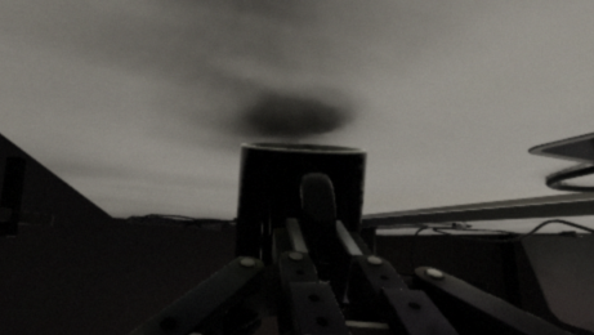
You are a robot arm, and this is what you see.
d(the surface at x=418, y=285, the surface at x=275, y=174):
88 mm.
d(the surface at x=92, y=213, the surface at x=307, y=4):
1941 mm.
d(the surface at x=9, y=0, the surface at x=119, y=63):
50 mm.
